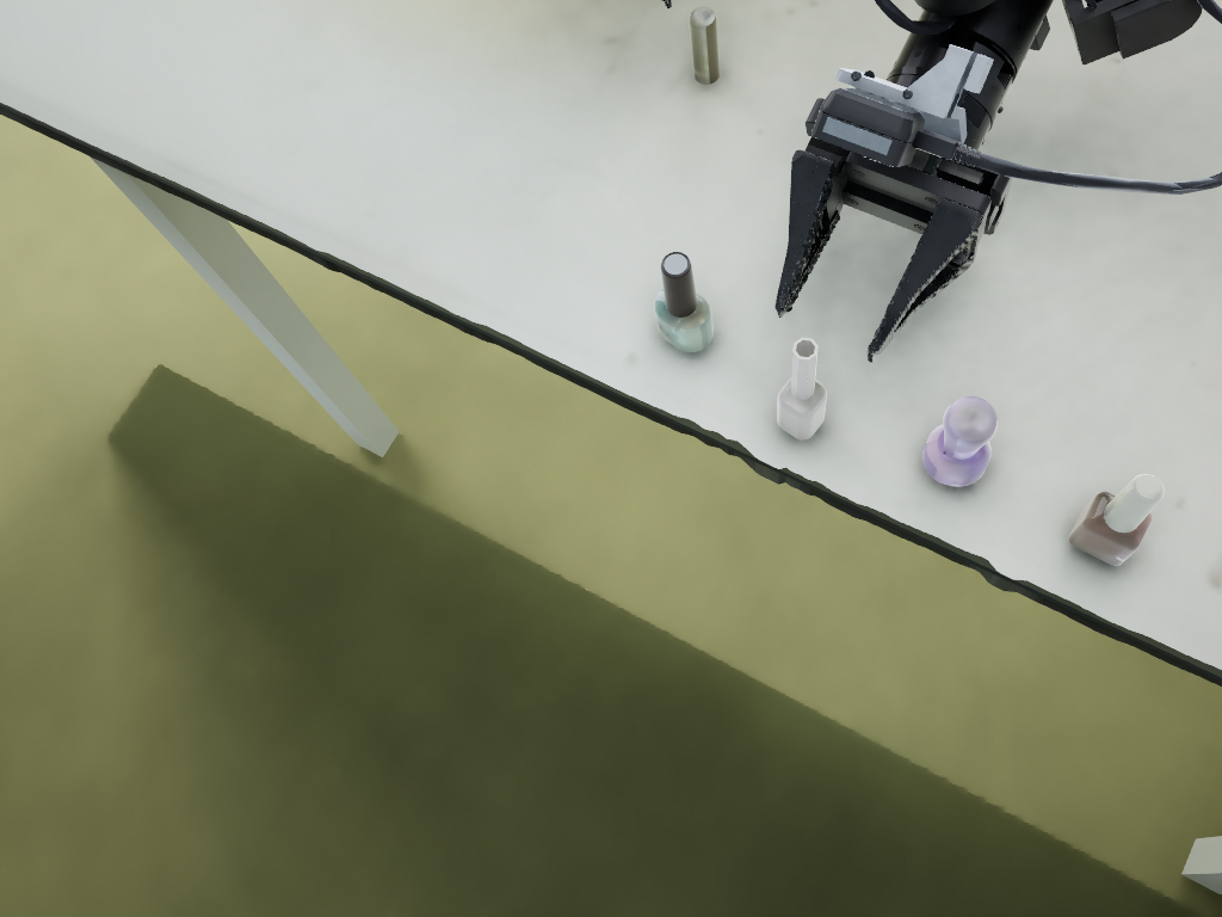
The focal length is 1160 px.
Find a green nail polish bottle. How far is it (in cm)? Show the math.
Position in the image: (696, 324)
Edge pixels: (656, 320), (712, 320)
Apparent size = 712 - 656 = 56 px
True size ~ 3.1 cm
Depth = focal length * true size / apparent size = 1160 * 3.1 / 56 = 64.2 cm
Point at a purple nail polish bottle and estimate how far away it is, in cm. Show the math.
Position in the image: (931, 459)
Edge pixels: (924, 448), (985, 470)
Apparent size = sqrt((985 - 924)**2 + (470 - 448)**2) = 65 px
True size ~ 3.2 cm
Depth = focal length * true size / apparent size = 1160 * 3.2 / 65 = 57.1 cm
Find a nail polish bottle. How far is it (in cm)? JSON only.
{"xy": [800, 402], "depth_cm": 59.3}
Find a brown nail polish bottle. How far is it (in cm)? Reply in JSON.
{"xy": [1105, 541], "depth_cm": 56.2}
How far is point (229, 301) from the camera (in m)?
1.11
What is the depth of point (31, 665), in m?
1.44
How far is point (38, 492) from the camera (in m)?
1.52
